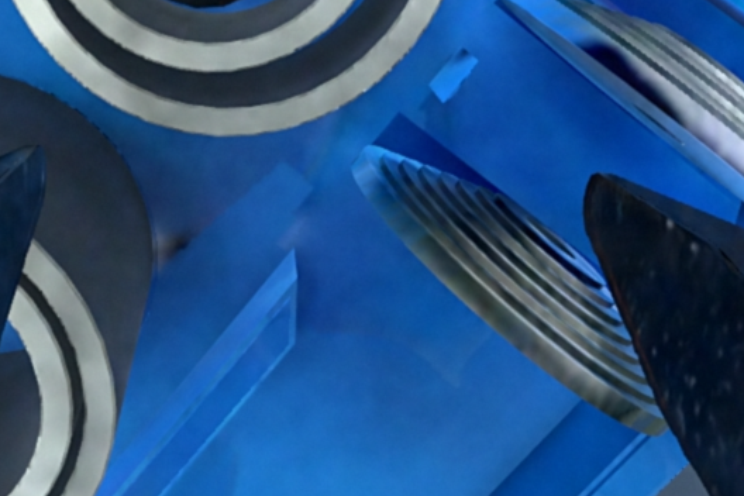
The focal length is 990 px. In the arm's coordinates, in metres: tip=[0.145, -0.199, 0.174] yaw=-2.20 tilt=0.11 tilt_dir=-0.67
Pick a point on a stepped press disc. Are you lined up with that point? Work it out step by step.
Stepped press disc: at (648, 59)
Spot straight below the gripper: (288, 44)
Offset right in the image ≈ 0.061 m
Offset up in the image ≈ 0.008 m
Image right, in the arm's axes = (cos(yaw), sin(yaw)) = (cos(-2.20), sin(-2.20)) = (-0.589, -0.808)
Image up, in the arm's axes = (-sin(yaw), cos(yaw)) = (0.808, -0.589)
Move = offset right × image right + offset up × image up = 0.061 × (-0.589, -0.808) + 0.008 × (0.808, -0.589) = (-0.029, -0.054) m
Target = tip + move = (0.145, -0.199) + (-0.029, -0.054) = (0.116, -0.253) m
Distance to move = √((-0.029)² + (-0.054)²) = 0.061 m
Lined up (within 0.02 m)? 0.061 ≥ 0.02, so no
